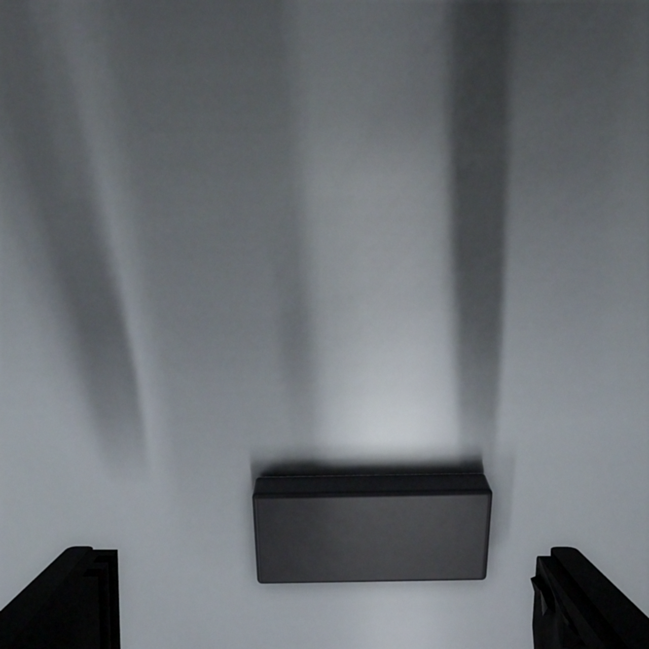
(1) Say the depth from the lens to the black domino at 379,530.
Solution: 4.8 inches
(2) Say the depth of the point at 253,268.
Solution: 4.5 inches
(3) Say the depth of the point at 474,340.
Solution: 4.6 inches
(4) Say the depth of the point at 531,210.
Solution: 4.4 inches
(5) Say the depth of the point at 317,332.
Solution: 4.6 inches
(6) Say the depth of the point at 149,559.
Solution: 5.2 inches
